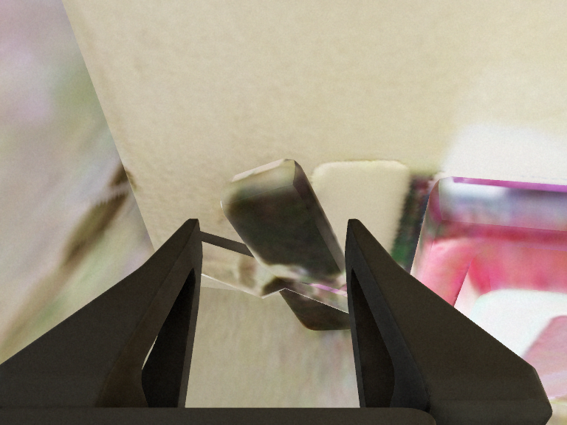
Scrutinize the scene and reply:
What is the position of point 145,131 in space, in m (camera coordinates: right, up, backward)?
(-0.038, 0.023, -0.146)

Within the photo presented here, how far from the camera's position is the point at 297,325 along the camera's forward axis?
0.210 meters

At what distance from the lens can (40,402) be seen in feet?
0.258

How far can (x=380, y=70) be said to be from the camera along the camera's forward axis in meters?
0.119

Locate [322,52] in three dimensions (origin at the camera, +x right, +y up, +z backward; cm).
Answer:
(0.9, 3.6, -11.7)

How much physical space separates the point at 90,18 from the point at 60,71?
1.4 cm

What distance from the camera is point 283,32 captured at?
0.376 ft

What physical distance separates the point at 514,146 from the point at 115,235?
0.378 ft

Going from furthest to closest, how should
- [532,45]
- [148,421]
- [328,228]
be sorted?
1. [328,228]
2. [532,45]
3. [148,421]

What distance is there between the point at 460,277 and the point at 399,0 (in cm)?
8.0

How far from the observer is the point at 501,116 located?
125 millimetres

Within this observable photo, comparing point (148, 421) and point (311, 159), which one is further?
point (311, 159)

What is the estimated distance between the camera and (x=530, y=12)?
103mm

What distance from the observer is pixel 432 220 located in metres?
0.137

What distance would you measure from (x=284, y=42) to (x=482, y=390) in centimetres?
8.1

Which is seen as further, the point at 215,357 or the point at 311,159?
the point at 215,357

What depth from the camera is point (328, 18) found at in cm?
11.0
